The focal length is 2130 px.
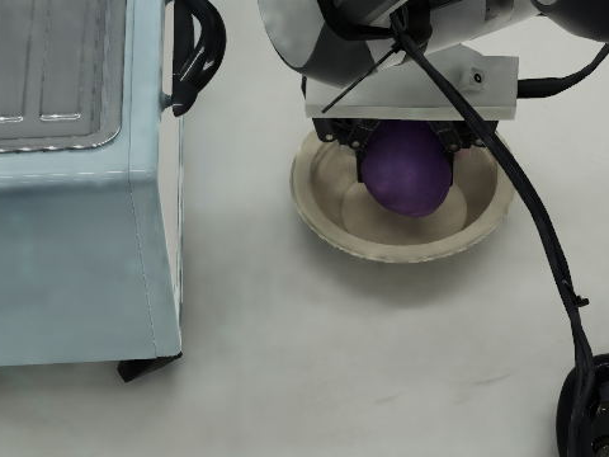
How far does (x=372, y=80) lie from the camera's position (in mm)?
1326

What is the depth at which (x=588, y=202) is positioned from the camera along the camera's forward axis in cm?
151.5

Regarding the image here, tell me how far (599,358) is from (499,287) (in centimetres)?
11.1

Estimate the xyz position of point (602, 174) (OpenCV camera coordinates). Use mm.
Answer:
(214, -39, 1533)

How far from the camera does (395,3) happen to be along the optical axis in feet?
3.696

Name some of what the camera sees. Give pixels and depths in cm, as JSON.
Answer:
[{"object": "light blue toaster oven", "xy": [4, 276], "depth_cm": 133.3}]

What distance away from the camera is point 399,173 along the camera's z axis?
1.466 meters

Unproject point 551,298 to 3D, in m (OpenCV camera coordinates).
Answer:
(0.169, 0.048, 1.457)

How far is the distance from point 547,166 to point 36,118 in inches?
16.07

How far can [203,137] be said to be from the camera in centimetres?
157.5

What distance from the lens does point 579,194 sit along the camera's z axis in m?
1.520

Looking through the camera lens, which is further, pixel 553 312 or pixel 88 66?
pixel 553 312

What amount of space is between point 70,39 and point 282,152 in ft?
0.812

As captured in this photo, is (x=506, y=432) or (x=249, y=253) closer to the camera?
(x=506, y=432)

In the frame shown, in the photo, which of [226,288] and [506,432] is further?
[226,288]

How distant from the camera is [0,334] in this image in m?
1.375

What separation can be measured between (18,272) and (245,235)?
225 mm

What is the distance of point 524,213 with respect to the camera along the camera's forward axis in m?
1.510
